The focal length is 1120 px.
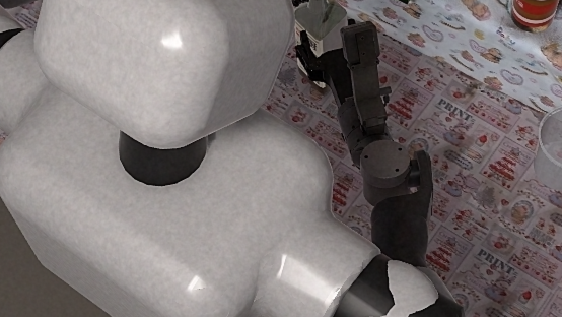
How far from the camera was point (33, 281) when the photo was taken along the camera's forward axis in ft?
7.000

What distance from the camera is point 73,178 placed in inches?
35.58

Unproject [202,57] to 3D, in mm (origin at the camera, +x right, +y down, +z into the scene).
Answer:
(-51, -65, 722)

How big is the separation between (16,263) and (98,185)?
1316mm

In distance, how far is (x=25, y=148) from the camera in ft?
3.008

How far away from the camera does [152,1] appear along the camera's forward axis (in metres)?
0.723

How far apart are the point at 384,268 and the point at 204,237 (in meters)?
0.148

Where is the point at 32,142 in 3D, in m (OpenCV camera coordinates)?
(-0.206, -0.013, 0.919)

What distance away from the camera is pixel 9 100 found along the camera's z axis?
975 millimetres

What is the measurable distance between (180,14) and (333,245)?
0.870ft

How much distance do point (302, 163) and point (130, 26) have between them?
0.236 meters

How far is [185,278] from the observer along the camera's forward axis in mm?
867

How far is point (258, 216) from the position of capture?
0.889m

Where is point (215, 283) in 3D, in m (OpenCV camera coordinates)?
(-0.051, 0.098, 0.868)

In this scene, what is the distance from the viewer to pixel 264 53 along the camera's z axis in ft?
2.558

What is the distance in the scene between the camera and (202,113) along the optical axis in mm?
749

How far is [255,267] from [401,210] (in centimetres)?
46.3
